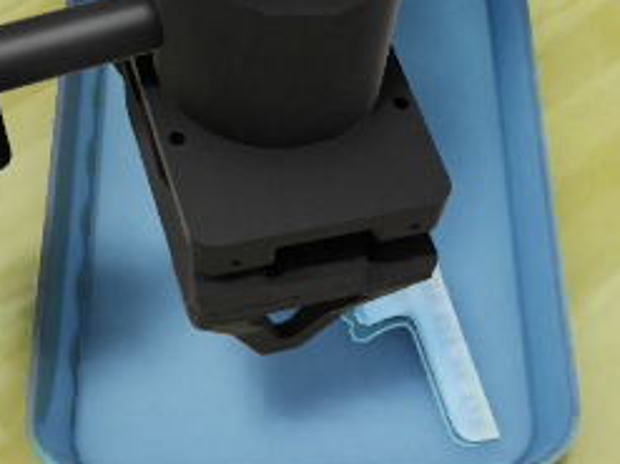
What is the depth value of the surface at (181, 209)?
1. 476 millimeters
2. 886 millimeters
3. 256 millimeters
3
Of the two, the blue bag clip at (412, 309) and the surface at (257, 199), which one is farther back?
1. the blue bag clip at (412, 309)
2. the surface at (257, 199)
1
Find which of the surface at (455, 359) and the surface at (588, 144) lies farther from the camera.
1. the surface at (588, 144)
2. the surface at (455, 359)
1
